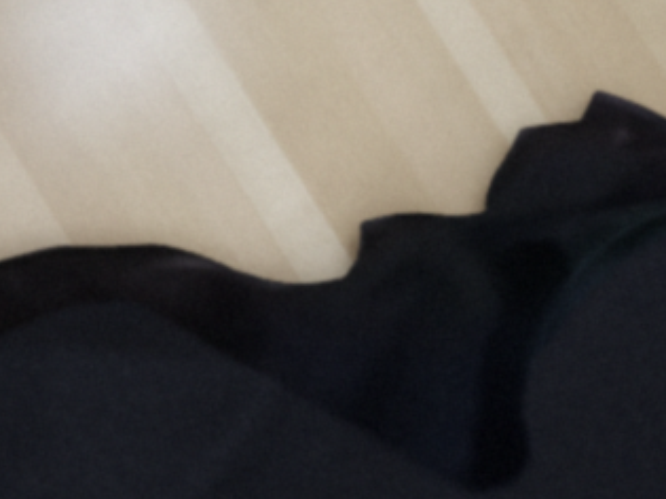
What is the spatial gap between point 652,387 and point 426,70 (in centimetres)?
21.9

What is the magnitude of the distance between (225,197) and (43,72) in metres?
0.089

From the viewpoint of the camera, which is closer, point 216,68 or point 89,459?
point 89,459

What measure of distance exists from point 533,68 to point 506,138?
0.138ft

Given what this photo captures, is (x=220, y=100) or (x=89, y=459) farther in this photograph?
(x=220, y=100)

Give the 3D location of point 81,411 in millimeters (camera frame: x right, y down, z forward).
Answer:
(-87, 56, 604)

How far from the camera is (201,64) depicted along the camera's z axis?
0.731m

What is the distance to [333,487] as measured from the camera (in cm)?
61.7

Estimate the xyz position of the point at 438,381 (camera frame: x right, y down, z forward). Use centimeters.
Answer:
(3.8, 4.7, 62.9)

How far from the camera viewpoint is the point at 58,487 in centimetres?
59.1

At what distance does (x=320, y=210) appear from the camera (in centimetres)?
73.5

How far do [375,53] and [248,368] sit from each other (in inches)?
7.98

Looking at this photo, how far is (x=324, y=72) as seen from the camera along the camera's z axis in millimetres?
758

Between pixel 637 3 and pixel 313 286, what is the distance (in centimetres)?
25.4

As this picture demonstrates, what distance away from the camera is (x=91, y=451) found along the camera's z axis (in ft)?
1.965

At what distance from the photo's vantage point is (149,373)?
619 mm

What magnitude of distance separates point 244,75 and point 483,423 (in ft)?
0.670

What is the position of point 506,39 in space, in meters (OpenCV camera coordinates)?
(0.080, -0.097, 0.811)

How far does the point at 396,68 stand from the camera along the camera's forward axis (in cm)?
77.6

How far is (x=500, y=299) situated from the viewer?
64.2 centimetres
